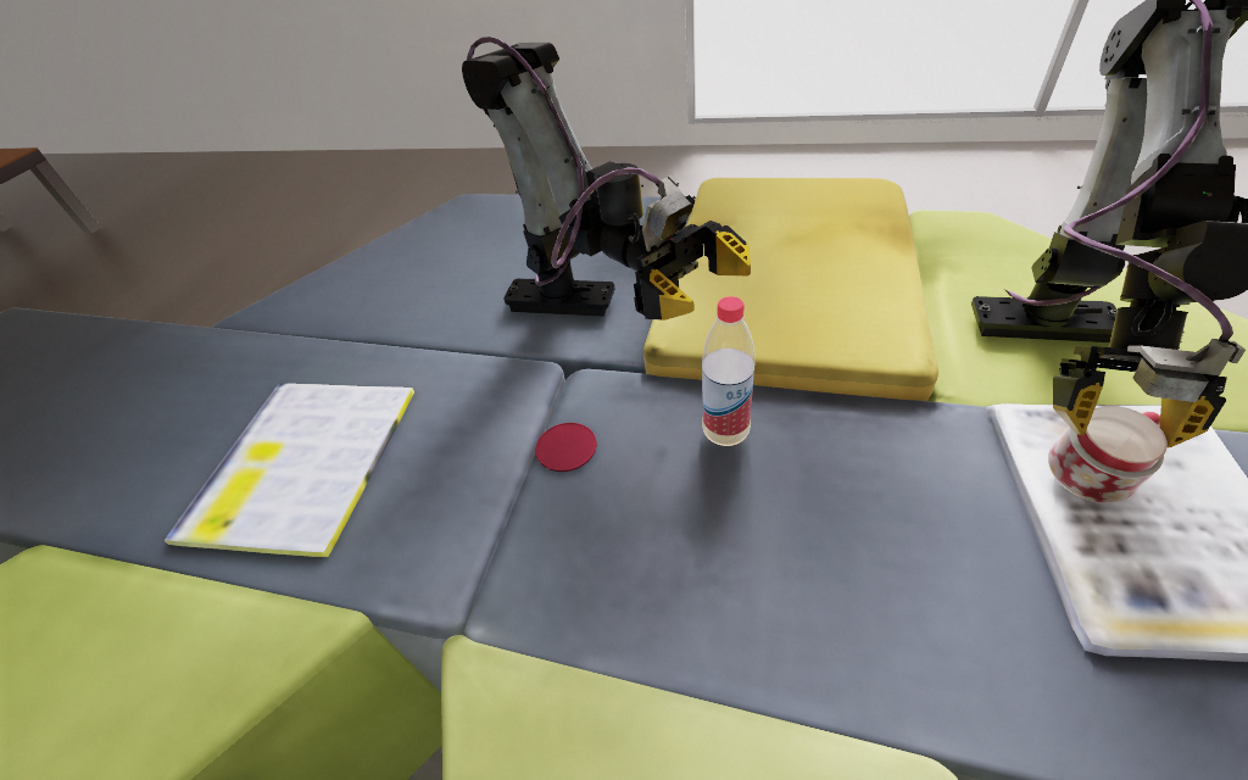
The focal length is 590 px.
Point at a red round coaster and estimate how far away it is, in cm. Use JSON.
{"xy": [570, 449], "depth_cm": 84.9}
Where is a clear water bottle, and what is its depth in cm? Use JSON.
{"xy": [729, 354], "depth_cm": 70.6}
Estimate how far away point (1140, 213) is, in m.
0.613
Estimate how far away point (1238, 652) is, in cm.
56.7
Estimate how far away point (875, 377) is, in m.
0.842
